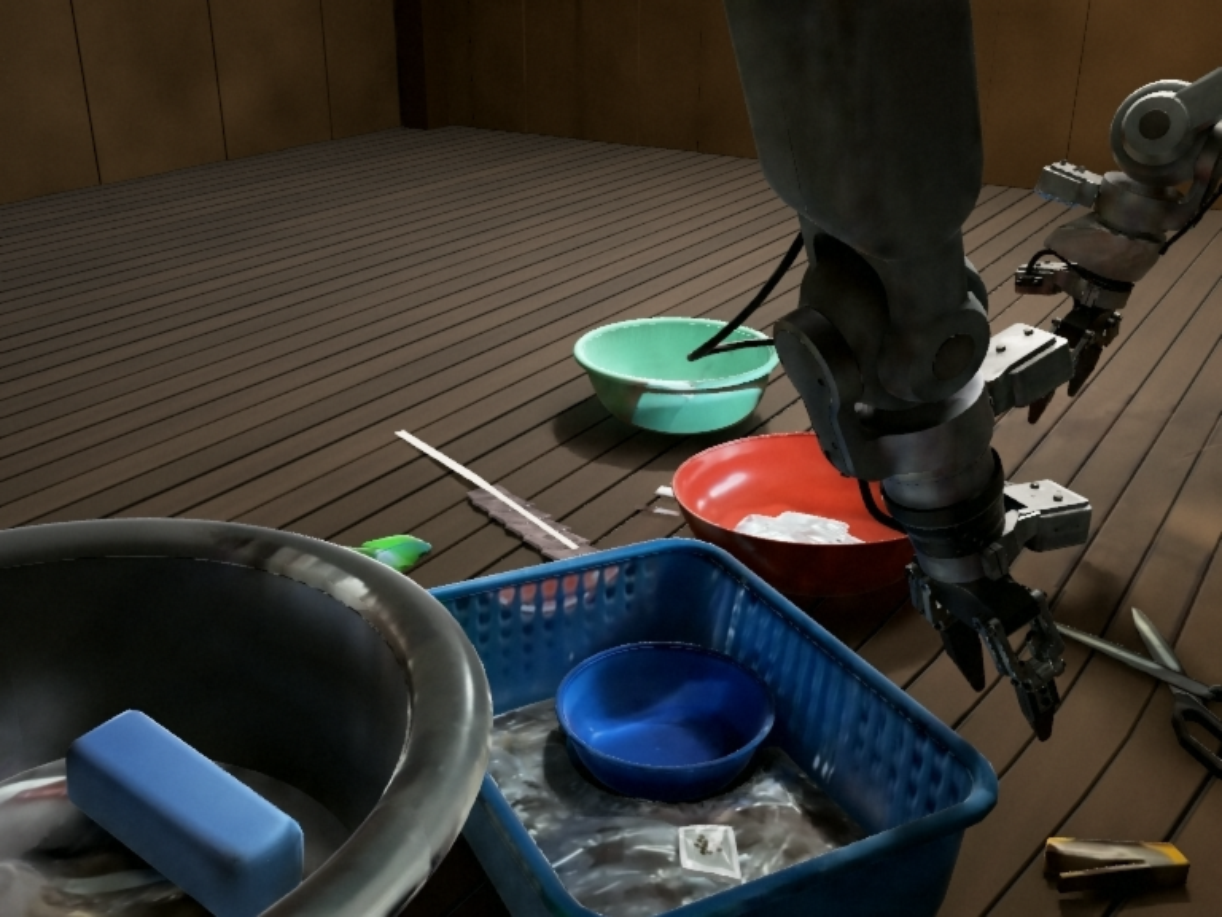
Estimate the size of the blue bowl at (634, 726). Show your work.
Actual span: about 16.4 cm
Edge pixels: (558, 721), (774, 721)
Span in pixels = 774 - 558 = 216 px
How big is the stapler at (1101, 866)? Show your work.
Actual span: about 9.6 cm
Edge pixels: (1043, 864), (1188, 871)
Span in pixels = sqrt((1188 - 1043)^2 + (871 - 864)^2) = 145 px
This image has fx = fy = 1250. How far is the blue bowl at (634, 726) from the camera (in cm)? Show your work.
Depth = focal length * actual span / span in pixels = 1250 * 16.4 / 216 = 94.9 cm
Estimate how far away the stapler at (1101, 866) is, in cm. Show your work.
Depth = focal length * actual span / span in pixels = 1250 * 9.6 / 145 = 82.8 cm
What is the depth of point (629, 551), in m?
1.055
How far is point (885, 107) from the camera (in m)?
0.519
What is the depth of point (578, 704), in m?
1.001
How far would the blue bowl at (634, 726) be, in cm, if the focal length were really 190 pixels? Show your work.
Depth = focal length * actual span / span in pixels = 190 * 16.4 / 216 = 14.4 cm
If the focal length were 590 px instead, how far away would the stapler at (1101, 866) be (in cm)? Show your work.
Depth = focal length * actual span / span in pixels = 590 * 9.6 / 145 = 39.1 cm
